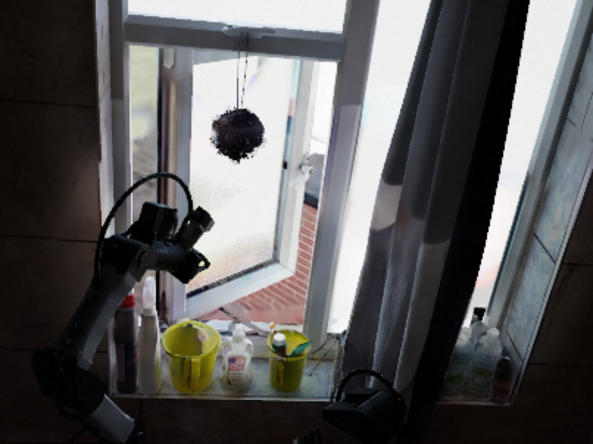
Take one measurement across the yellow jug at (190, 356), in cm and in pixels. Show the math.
Real span ≈ 12.2 cm
Edges: (165, 356), (215, 356)
Span in pixels = 215 - 165 = 50 px
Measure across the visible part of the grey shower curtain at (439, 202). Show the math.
Real span ≈ 23.6 cm
Edges: (378, 189), (492, 214)
Span in pixels = √((492 - 378)² + (214 - 189)²) = 117 px
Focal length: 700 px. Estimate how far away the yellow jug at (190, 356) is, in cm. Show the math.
Depth = focal length · real span / span in pixels = 700 · 12.2 / 50 = 170.8 cm
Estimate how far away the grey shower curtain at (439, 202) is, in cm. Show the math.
Depth = focal length · real span / span in pixels = 700 · 23.6 / 117 = 141.2 cm
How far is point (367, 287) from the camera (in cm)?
152.3
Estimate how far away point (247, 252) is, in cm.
203.4
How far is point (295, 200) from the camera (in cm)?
202.9
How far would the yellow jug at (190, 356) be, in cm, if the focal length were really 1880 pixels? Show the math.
Depth = focal length · real span / span in pixels = 1880 · 12.2 / 50 = 458.7 cm
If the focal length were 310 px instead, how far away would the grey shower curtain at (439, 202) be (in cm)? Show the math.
Depth = focal length · real span / span in pixels = 310 · 23.6 / 117 = 62.5 cm
